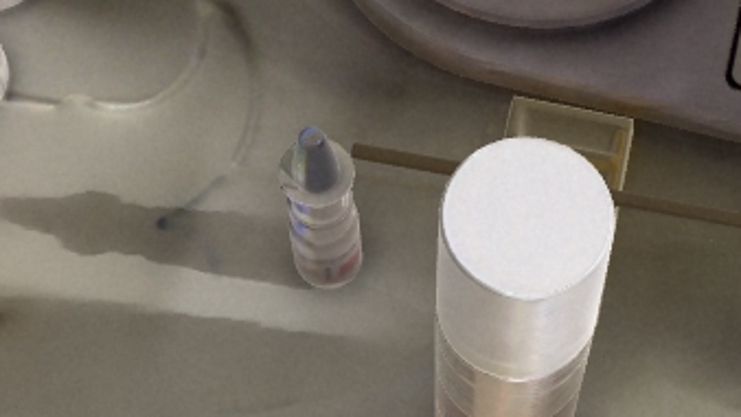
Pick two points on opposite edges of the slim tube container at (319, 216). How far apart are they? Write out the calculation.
Actual span ≈ 2.3 cm
Edges: (287, 220), (357, 212)
Span in pixels = √((357 - 287)² + (220 - 212)²) = 70 px
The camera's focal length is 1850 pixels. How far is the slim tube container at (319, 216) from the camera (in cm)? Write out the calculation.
Distance = focal length · actual span / span in pixels = 1850 · 2.3 / 70 = 60.8 cm
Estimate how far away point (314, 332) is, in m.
0.656
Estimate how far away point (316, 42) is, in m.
0.695
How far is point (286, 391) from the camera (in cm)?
64.7
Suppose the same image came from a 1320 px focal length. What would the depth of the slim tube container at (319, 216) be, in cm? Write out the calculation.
Distance = focal length · actual span / span in pixels = 1320 · 2.3 / 70 = 43.4 cm
